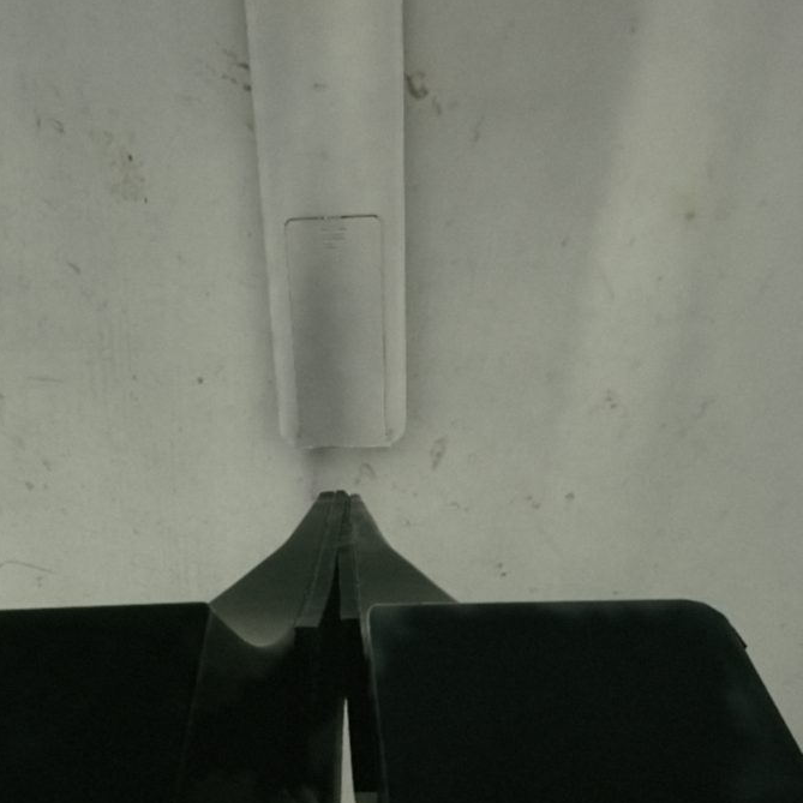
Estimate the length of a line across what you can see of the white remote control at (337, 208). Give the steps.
Physical size ≈ 3.5 cm
Endpoints: (261, 210), (404, 207)
Size in the image = √((404 - 261)² + (210 - 207)²) = 143 px
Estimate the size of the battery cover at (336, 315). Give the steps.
Physical size ≈ 6.1 cm
Endpoints: (333, 216), (342, 447)
Size in the image = √((342 - 333)² + (447 - 216)²) = 231 px
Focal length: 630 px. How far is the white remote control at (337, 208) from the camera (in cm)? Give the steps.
Distance = focal length × physical size / size in the image = 630 × 3.5 / 143 = 15.4 cm
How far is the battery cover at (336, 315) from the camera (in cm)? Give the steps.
Distance = focal length × physical size / size in the image = 630 × 6.1 / 231 = 16.6 cm
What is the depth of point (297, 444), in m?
0.178
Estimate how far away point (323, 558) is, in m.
0.102
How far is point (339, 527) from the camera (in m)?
0.118
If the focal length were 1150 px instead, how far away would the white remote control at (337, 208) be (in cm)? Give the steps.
Distance = focal length × physical size / size in the image = 1150 × 3.5 / 143 = 28.1 cm
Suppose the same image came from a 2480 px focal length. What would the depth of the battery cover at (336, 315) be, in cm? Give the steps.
Distance = focal length × physical size / size in the image = 2480 × 6.1 / 231 = 65.5 cm
